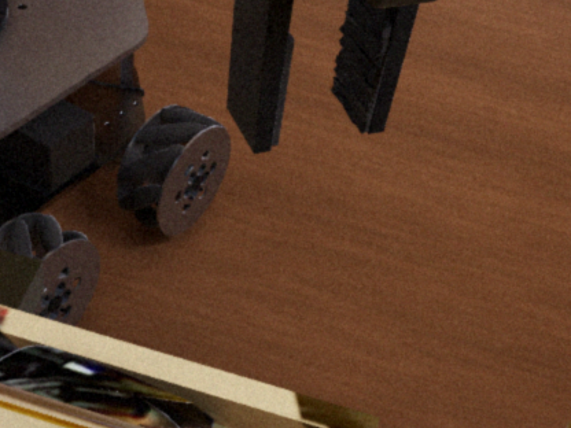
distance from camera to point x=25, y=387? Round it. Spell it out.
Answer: fifty-two centimetres
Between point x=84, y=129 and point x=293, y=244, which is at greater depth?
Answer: point x=293, y=244
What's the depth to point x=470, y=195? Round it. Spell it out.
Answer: one hundred sixty-one centimetres
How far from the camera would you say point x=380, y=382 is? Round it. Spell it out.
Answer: one hundred thirty-one centimetres
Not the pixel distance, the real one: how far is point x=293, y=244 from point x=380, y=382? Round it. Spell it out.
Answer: twenty-seven centimetres
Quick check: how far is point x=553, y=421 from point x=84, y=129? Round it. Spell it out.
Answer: seventy-three centimetres
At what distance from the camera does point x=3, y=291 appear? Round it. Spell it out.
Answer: eighty-one centimetres
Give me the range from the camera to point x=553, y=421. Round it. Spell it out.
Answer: one hundred twenty-nine centimetres
